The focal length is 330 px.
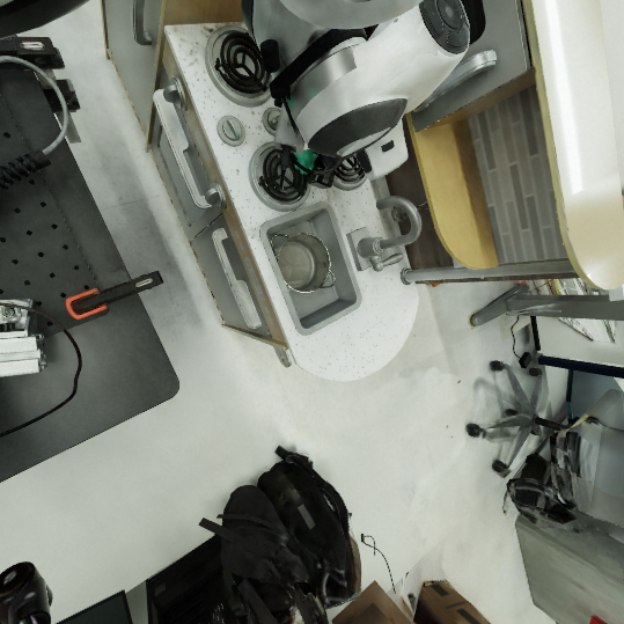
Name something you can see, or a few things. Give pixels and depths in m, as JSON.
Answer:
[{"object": "black bag", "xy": [244, 531], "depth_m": 0.998}, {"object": "oven door", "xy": [177, 145], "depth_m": 0.695}, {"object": "silver pot", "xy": [296, 258], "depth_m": 0.772}]

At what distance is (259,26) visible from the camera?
1.017 feet

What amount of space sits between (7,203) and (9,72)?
146 mm

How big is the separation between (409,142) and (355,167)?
0.119 meters

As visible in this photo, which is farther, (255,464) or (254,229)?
(255,464)

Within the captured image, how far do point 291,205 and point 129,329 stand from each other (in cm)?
39.4

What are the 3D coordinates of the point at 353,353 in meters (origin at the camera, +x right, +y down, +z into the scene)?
(0.097, 0.098, 0.783)

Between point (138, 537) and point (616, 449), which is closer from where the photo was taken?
point (138, 537)

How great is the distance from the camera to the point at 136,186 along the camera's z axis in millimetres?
1040

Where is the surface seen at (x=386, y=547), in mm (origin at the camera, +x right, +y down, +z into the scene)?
(364, 1164, 1642)

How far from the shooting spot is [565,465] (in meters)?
1.692

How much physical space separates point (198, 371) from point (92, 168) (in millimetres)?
711

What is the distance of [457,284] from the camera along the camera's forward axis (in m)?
1.802

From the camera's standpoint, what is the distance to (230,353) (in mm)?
1214

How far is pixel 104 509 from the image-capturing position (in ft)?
3.404

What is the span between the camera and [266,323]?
783mm

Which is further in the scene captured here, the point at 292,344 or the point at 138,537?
the point at 138,537

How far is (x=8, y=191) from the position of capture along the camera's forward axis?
14.01 inches
